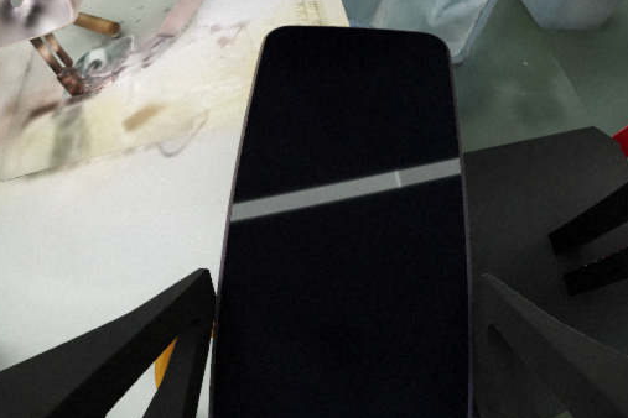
Operator: On which side, left or right, of the fingers is the wooden handled awl?
Robot: Left
Operator: The wooden handled awl — depth?
Robot: Around 255 mm
